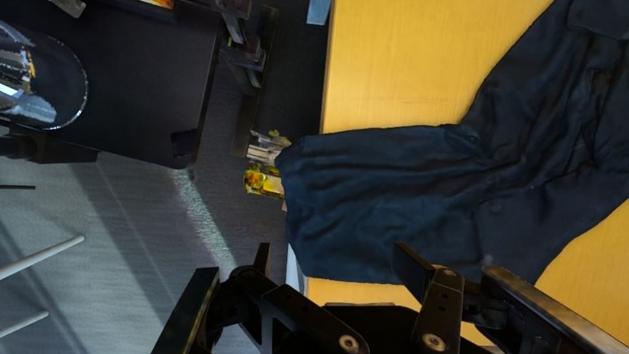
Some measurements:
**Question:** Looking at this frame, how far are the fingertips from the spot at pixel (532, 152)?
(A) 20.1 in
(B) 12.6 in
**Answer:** (B) 12.6 in

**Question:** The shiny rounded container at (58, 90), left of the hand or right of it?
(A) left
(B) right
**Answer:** (A) left

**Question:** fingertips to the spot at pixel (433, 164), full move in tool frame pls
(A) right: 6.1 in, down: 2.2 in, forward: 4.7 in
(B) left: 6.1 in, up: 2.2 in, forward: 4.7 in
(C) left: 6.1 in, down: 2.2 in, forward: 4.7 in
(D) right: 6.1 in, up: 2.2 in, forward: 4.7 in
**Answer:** (D) right: 6.1 in, up: 2.2 in, forward: 4.7 in

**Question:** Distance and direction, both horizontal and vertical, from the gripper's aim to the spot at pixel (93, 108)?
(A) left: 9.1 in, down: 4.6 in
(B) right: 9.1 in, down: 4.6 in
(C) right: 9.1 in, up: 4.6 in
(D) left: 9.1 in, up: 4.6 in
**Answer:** (D) left: 9.1 in, up: 4.6 in

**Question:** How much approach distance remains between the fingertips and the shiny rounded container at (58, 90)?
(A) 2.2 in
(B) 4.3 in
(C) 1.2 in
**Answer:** (A) 2.2 in

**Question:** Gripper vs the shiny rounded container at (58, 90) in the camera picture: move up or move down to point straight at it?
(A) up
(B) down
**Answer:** (A) up

